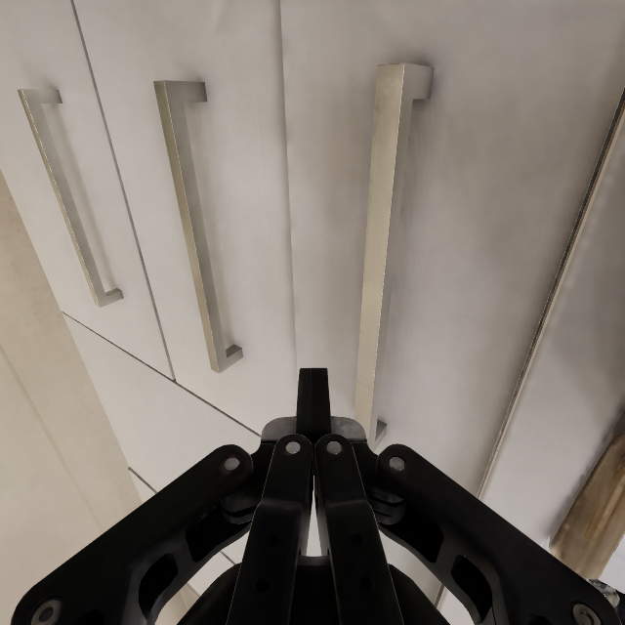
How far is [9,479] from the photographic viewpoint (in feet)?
2.53

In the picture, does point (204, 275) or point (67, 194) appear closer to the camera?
point (204, 275)

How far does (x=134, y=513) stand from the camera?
9.1 centimetres

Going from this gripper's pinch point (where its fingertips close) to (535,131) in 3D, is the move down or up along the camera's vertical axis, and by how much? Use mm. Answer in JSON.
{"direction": "up", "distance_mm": 105}

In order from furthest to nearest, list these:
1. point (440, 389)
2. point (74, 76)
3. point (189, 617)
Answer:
1. point (74, 76)
2. point (440, 389)
3. point (189, 617)

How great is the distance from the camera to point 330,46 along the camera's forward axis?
17.9cm

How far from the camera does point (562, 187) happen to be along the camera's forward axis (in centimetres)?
14.9

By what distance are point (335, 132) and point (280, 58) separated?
2.19 inches

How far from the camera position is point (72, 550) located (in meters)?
0.95

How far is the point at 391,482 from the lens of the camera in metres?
0.10

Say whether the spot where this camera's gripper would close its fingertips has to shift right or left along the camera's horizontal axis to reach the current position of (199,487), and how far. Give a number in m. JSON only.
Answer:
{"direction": "left", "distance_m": 0.031}

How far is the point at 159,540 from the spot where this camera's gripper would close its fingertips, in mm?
82

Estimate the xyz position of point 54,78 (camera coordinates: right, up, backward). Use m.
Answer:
(-0.253, 0.230, -0.351)

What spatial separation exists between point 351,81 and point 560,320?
0.15 m

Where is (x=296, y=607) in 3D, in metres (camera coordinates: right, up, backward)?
(-0.003, -0.063, -0.076)

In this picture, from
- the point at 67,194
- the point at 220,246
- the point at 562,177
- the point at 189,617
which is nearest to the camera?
the point at 189,617

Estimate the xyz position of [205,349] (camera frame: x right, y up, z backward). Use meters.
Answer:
(-0.120, -0.041, -0.402)

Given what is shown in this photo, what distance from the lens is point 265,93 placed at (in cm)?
22.0

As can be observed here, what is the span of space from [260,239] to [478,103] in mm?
169

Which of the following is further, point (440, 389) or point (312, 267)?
point (312, 267)

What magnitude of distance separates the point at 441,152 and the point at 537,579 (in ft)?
0.54

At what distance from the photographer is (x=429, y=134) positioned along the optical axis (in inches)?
6.69

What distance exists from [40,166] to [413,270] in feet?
1.64

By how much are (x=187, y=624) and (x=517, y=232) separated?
182 millimetres

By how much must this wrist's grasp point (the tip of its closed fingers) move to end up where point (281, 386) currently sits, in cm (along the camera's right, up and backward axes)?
(-3.0, -3.9, -18.8)

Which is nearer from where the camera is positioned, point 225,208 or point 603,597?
point 603,597

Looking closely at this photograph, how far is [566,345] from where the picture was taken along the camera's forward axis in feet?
0.51
